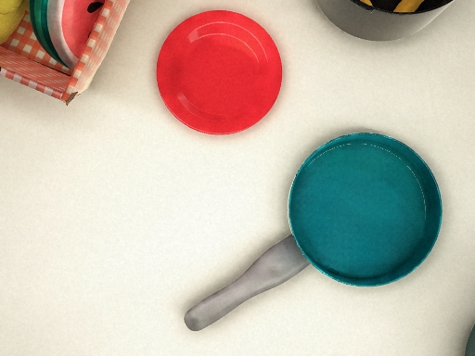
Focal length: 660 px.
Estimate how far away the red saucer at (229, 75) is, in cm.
51.2
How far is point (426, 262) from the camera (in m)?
0.512
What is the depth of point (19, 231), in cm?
50.5
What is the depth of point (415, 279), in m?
0.511
